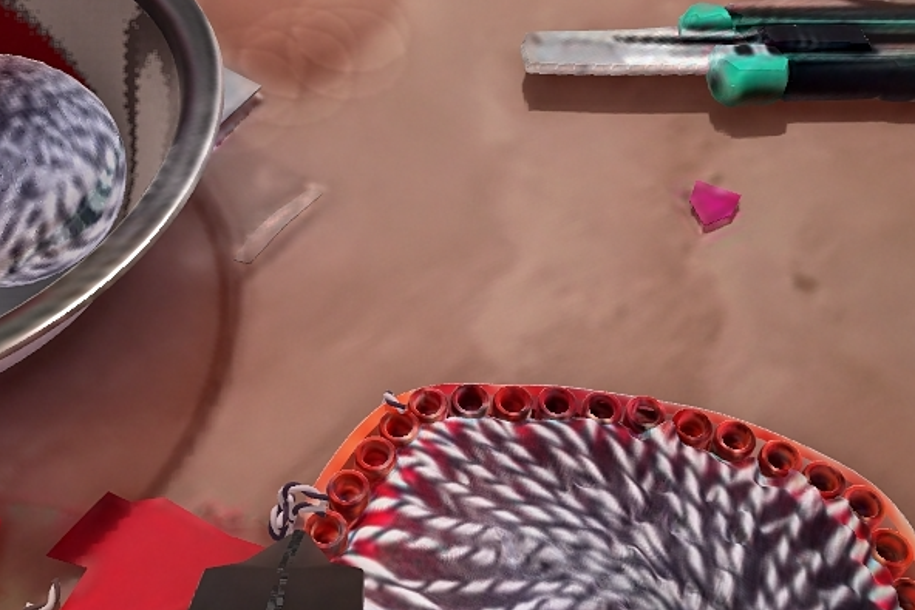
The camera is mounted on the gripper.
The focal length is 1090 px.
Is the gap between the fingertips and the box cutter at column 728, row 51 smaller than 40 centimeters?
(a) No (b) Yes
(b)
